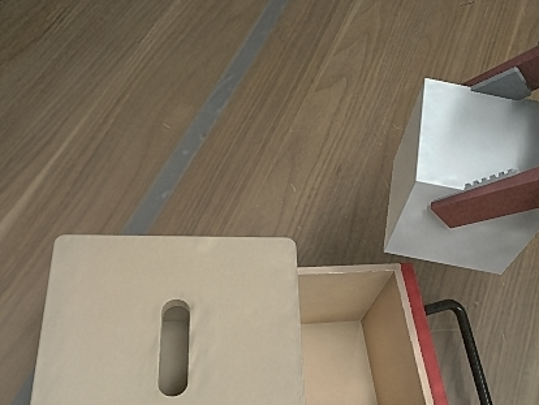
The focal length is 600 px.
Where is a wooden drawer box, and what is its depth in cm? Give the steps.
Location: (201, 383)
Edges: (35, 371), (303, 371)
Span in the image = 303 − 35 = 268 px
Physical span ≈ 14.9 cm
Depth = focal length × physical span ÷ span in the image = 600 × 14.9 ÷ 268 = 33.4 cm
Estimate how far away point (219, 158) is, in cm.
54.8
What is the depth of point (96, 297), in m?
0.353
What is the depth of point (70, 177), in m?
0.519
